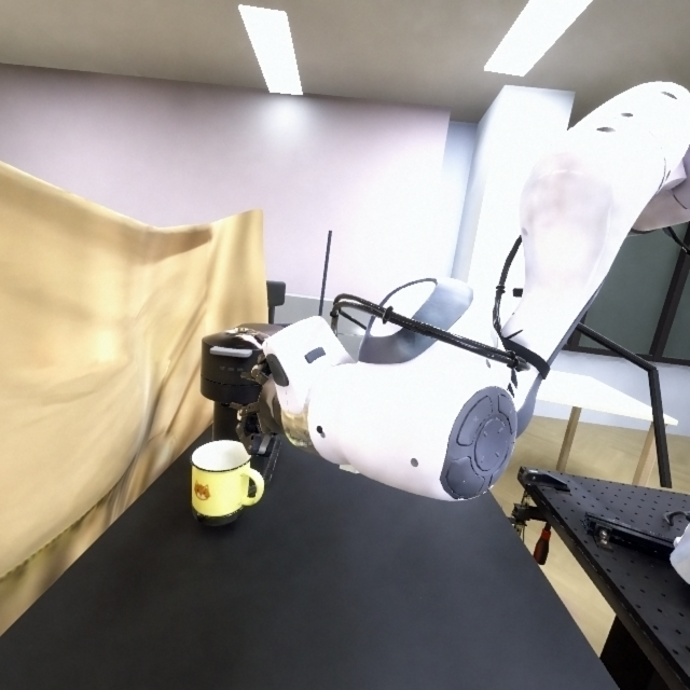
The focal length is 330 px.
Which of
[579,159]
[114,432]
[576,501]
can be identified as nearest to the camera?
[579,159]

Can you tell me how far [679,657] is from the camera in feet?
1.349

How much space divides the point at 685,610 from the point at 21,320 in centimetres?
104.1

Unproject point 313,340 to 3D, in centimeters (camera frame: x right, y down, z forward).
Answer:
(-2.9, -0.4, 29.4)

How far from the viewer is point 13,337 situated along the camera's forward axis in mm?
453

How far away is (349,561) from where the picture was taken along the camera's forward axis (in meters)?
0.505

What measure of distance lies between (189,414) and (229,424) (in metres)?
0.623

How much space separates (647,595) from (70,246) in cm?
102.0

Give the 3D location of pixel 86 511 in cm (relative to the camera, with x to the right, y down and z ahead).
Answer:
(-47.2, 30.4, 59.8)

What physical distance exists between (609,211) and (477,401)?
0.246 metres

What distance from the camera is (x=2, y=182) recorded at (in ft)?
1.362

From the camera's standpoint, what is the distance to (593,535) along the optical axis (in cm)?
60.4

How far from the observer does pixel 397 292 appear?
289 mm

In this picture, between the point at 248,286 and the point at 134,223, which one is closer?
the point at 134,223

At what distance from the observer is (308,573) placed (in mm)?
476

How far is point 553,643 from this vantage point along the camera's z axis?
1.377 ft

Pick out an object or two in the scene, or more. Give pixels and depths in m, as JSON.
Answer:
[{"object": "round drip tray", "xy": [197, 515], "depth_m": 0.519}, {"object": "yellow mug", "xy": [209, 495], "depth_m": 0.496}]

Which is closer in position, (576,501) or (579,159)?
(579,159)
